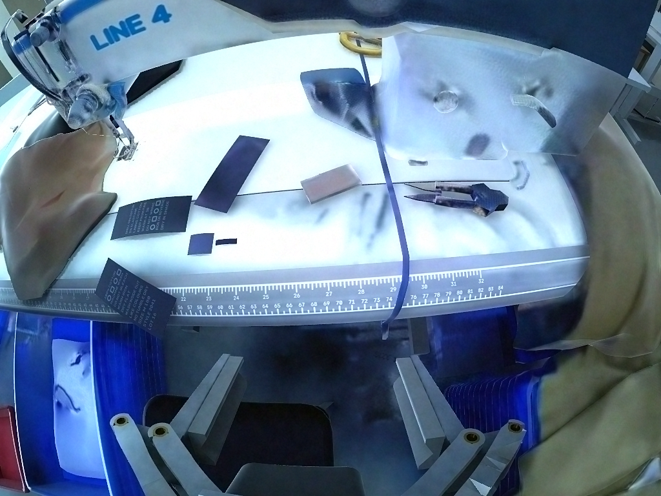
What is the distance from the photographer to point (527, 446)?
0.331 meters

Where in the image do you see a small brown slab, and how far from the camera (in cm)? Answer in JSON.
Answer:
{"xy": [345, 179], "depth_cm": 26.7}

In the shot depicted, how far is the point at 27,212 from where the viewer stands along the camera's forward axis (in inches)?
10.09

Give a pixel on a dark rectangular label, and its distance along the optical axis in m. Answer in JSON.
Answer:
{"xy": [156, 307], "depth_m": 0.233}

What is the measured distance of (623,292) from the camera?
223mm

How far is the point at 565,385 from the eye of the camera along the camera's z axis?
35.3cm

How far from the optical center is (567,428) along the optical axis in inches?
12.10

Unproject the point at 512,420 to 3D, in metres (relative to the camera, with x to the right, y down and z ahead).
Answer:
(0.068, 0.064, 0.088)

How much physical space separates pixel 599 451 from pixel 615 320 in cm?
25.0

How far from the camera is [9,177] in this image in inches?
10.12

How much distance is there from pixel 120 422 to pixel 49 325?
46.69 inches

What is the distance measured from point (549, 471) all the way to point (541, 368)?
0.553 ft

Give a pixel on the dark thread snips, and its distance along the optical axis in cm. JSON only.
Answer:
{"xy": [481, 201], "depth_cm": 24.2}

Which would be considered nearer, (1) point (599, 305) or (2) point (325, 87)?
(1) point (599, 305)

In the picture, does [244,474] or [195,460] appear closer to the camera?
[244,474]

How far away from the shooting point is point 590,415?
302 mm

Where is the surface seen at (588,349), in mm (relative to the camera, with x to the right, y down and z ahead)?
(434, 171, 367)

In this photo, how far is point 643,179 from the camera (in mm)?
291

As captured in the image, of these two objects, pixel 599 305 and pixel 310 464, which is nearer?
pixel 599 305

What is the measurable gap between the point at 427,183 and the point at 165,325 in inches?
10.25
